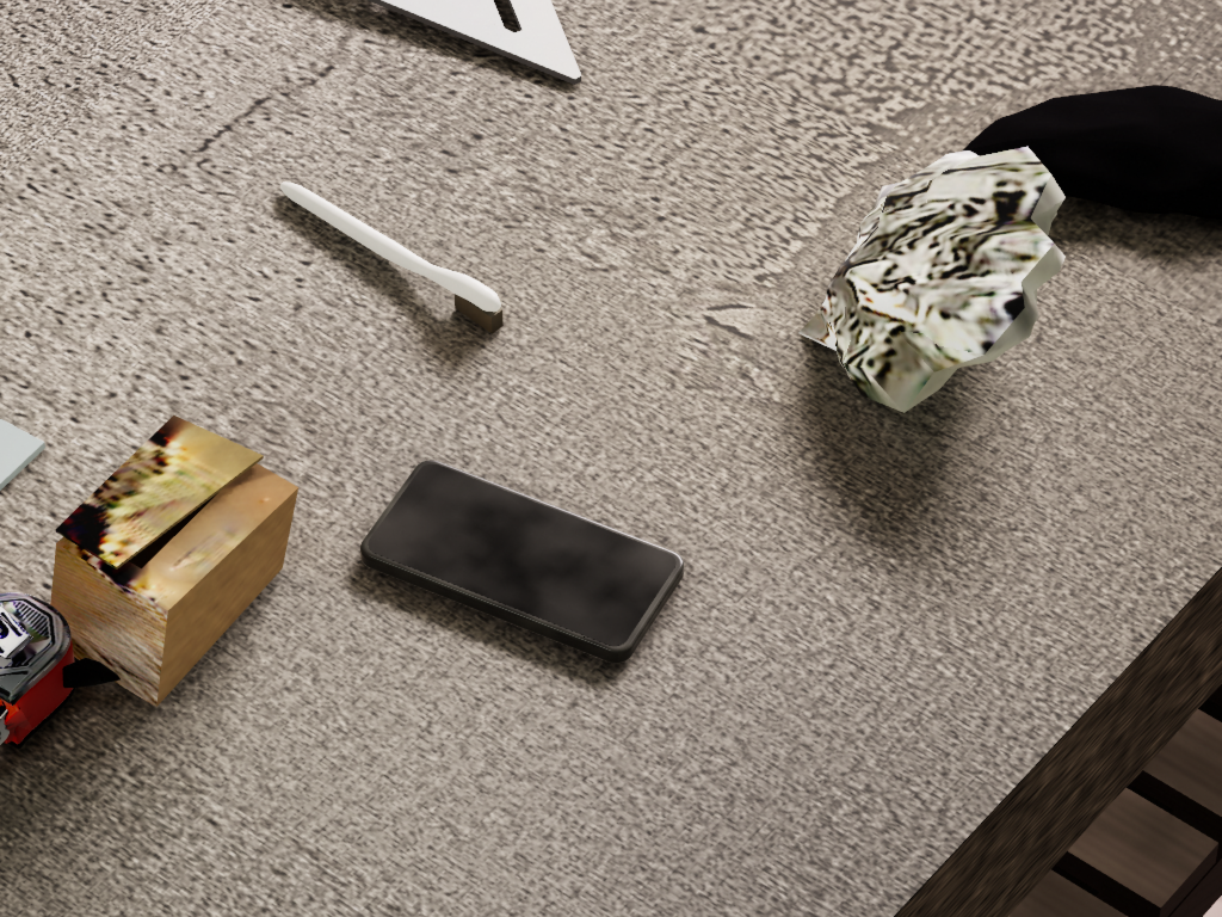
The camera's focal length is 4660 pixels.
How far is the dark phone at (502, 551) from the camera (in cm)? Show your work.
Real size: about 15.1 cm
Edges: (386, 506), (658, 613)
Apparent size = sqrt((658 - 386)^2 + (613 - 506)^2) = 292 px
Distance from the camera = focal length * real size / apparent size = 4660 * 15.1 / 292 = 241.0 cm
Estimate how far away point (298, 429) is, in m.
2.373
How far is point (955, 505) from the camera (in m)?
2.340
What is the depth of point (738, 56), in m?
2.559
